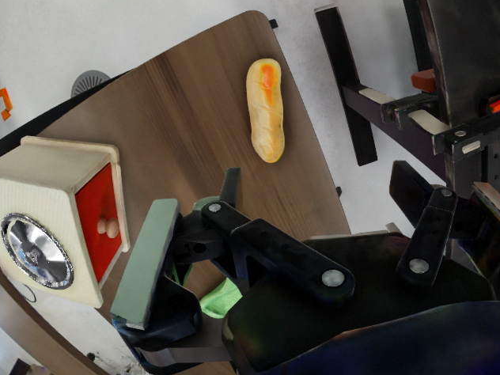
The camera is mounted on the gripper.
L/R offset from the gripper to the cream wooden box at [73, 199] ... left 18.9 centimeters
planar TCP move to the yellow bread roll toy at [259, 85] ... left 3.3 centimeters; up 3.2 centimeters
the cream wooden box at [73, 199] ahead of fingertips along the approach axis ... 2.7 centimeters
fingertips to the yellow bread roll toy at [259, 85] along approach axis ... 11.0 centimeters
the silver pot lid at [32, 251] lateral offset from jaws ... left 26.2 centimeters
jaws-to-point [448, 20] translation ... right 12.8 centimeters; up 10.3 centimeters; forward 7.0 centimeters
